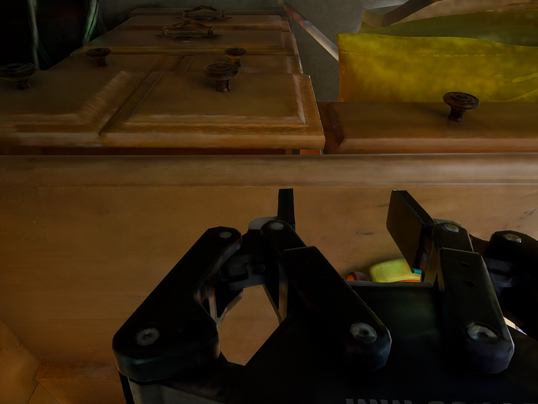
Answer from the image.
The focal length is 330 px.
Prompt: Please tell me how far I should go up or down in the gripper's own frame to center on pixel 433,94. (in cm) Just the number. Count up as positive.
Response: +1.4

Prompt: how much do i slide the jaws over and up or down so they're lined up on pixel 242,74
(in cm) Just the number. Count left and up as positive.
Response: +6.8, +4.7

Prompt: If I wanted my jaws lined up with pixel 433,94, how far would I slide sideways? (in cm) Just the number. Count left as positive.
Response: -17.8

